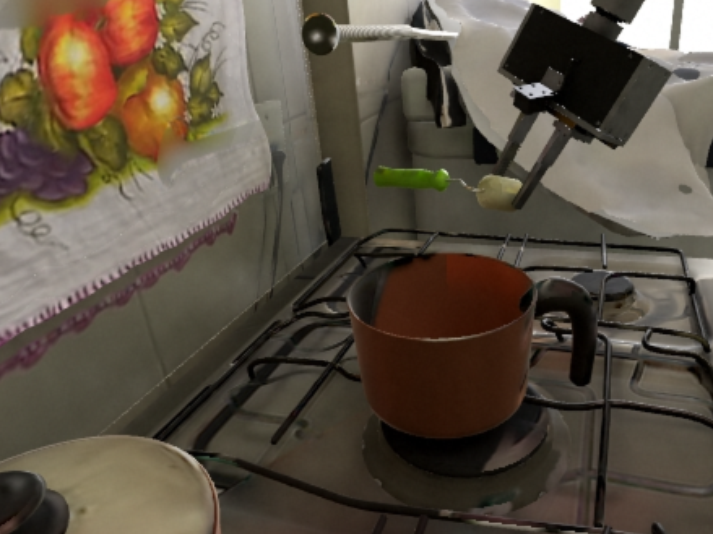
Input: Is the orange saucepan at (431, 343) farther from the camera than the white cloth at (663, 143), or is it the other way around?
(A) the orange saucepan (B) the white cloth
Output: B
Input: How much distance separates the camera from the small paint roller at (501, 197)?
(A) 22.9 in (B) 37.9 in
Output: A
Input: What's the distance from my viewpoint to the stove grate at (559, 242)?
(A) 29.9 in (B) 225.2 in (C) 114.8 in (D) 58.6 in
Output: A
